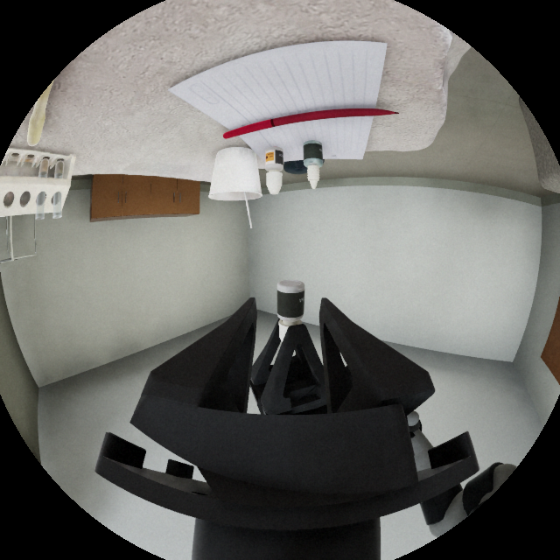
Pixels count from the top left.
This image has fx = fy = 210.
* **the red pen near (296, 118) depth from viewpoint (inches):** 5
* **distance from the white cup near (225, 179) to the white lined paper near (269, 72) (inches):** 6
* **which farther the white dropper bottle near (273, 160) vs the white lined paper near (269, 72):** white dropper bottle
